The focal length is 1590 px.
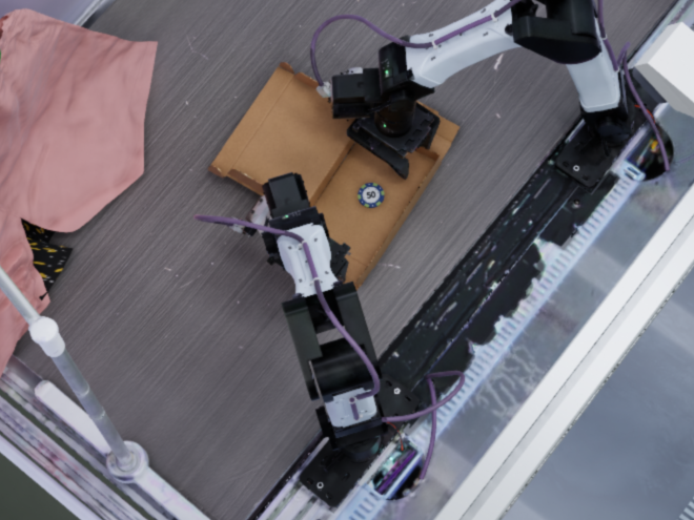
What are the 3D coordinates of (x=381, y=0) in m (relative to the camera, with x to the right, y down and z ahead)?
(0.054, -0.409, 2.501)

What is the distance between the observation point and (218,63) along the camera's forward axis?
2483 mm

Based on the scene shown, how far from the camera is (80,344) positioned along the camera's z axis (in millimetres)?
2353

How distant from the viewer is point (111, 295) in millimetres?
2374

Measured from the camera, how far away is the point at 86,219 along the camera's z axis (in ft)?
7.855

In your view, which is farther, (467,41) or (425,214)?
(425,214)

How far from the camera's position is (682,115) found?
2407mm

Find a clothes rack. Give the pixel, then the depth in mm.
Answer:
(134, 456), 2268 mm

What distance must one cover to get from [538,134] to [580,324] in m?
0.305

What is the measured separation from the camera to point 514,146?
2411mm

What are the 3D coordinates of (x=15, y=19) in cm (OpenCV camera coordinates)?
(-42.1, -30.5, 201.7)

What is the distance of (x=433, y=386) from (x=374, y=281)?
0.616 ft

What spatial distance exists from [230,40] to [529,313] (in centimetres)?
64.1

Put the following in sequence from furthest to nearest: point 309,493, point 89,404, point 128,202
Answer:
1. point 128,202
2. point 309,493
3. point 89,404

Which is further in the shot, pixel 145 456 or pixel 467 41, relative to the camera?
pixel 145 456

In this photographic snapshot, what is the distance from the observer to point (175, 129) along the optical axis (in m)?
2.452

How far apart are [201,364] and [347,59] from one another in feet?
1.743

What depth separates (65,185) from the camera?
2.380 m
